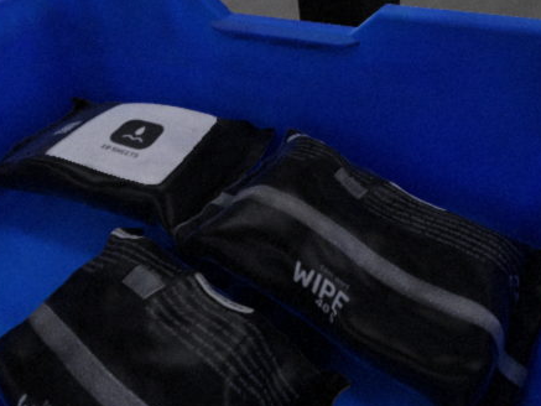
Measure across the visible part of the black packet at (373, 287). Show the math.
Physical size ~ 12.7 cm
Edges: (203, 209), (529, 359)
Size in pixels = sqrt((529 - 203)**2 + (359 - 209)**2) = 359 px
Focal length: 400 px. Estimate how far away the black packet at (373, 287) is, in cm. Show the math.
Depth = focal length * physical size / size in pixels = 400 * 12.7 / 359 = 14.2 cm
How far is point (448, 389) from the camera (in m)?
0.11
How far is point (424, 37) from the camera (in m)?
0.15
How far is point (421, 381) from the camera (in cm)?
11.6
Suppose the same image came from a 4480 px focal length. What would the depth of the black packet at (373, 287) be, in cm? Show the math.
Depth = focal length * physical size / size in pixels = 4480 * 12.7 / 359 = 158.5 cm
